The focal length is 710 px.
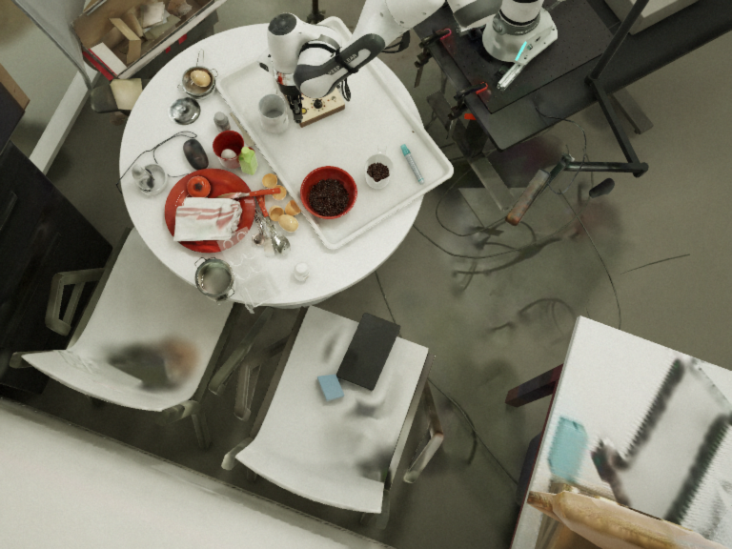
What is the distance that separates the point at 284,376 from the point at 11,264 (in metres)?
0.877

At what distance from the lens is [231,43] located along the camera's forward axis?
220.8cm

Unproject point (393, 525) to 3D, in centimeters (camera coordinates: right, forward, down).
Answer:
(9.7, 252.2, 89.8)

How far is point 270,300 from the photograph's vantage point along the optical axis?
198.4 centimetres

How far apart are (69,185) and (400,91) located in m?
1.463

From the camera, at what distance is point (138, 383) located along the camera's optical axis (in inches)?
83.89

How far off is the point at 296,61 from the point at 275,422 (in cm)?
107.3

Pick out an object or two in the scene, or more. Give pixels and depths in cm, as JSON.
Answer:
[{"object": "black notebook", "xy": [367, 350], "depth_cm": 219.9}, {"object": "metal pot", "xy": [212, 280], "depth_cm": 193.9}, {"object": "white red towel", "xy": [202, 221], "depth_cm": 197.0}, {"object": "white chair", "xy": [308, 458], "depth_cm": 210.9}, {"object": "white mug", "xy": [273, 119], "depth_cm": 203.2}]

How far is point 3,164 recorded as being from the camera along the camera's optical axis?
1891mm

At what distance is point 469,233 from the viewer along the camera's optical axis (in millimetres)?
2845

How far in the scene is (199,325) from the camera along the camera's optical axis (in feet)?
7.332

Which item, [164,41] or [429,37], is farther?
[164,41]

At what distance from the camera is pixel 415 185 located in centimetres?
209.5

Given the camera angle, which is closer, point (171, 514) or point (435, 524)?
point (171, 514)

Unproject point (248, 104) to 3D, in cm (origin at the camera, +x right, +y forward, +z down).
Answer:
(-35.8, 214.6, -51.7)

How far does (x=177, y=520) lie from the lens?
115.9 cm

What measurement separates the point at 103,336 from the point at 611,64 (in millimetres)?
1766

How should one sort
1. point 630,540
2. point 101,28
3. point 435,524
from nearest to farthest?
point 630,540 < point 101,28 < point 435,524
